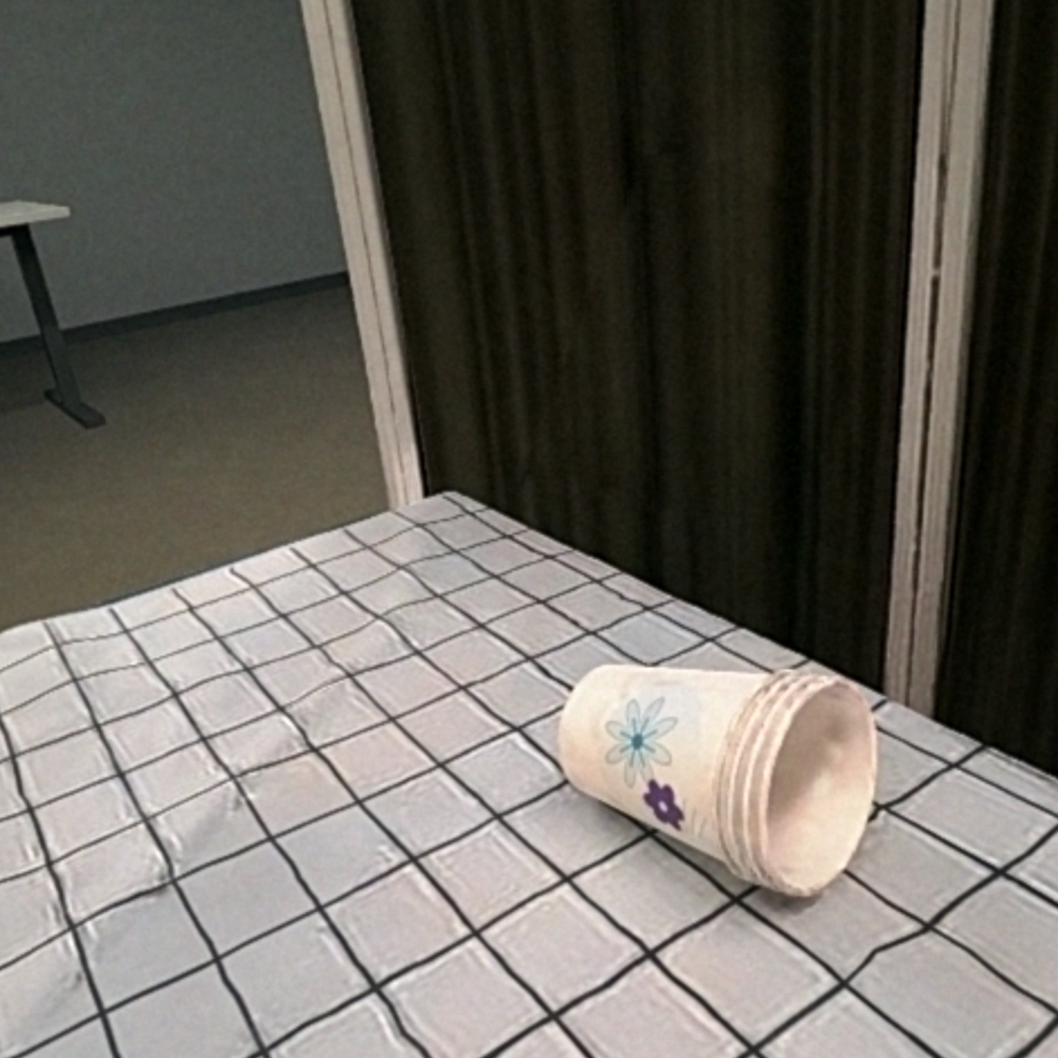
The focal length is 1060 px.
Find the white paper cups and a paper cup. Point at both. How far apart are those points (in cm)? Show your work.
White paper cups: pixel (625, 740), depth: about 37.2 cm
Paper cup: pixel (825, 742), depth: about 38.3 cm
Difference across the image: about 7.3 cm
Depth difference = 38.3 - 37.2 = 1.1 cm
Straight-line distance = sqrt(difference across the image^2 + depth difference^2) = sqrt(7.3^2 + 1.1^2) = 7.4 cm
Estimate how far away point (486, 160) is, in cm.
86.9
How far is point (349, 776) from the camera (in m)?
0.450
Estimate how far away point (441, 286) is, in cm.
92.9
